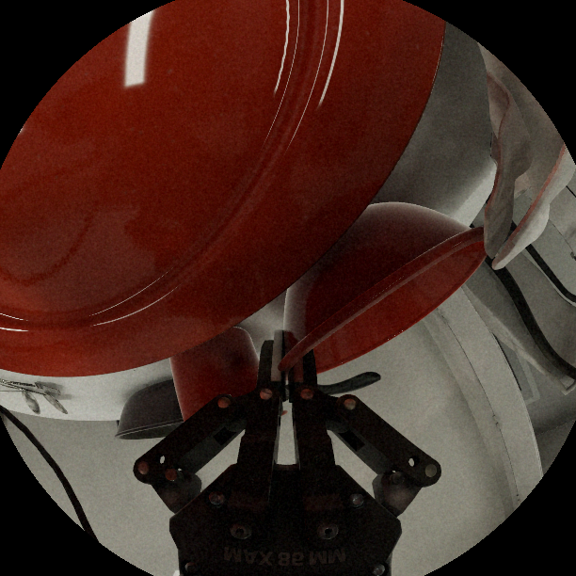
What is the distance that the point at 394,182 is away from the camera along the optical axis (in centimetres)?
11.3

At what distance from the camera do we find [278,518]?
43 millimetres

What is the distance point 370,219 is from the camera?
8.9 cm

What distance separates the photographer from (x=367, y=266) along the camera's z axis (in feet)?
0.24

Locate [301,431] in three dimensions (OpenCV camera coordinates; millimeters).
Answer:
(5, 56, 71)

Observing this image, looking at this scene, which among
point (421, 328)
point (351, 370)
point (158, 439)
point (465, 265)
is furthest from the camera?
point (421, 328)

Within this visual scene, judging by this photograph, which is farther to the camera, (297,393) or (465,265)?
(465,265)

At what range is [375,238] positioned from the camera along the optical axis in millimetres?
79

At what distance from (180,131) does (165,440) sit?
10.9 centimetres

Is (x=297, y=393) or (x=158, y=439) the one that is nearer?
(x=297, y=393)

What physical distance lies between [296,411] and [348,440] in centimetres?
3.3

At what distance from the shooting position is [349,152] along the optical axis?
0.182 ft

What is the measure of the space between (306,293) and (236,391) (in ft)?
0.30

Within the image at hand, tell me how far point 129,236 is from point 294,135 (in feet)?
0.21

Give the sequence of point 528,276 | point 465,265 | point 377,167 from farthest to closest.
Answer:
point 528,276
point 465,265
point 377,167

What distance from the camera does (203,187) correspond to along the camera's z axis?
0.06 m

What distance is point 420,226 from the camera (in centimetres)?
7.3

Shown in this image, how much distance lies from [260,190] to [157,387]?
0.25 metres

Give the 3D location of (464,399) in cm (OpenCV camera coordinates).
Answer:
(98.4, 61.5, 80.4)

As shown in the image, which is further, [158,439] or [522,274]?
[158,439]

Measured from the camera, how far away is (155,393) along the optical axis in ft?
0.65

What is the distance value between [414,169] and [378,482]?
0.17 metres

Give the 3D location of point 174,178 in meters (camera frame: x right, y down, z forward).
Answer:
(-0.035, -0.034, 0.054)
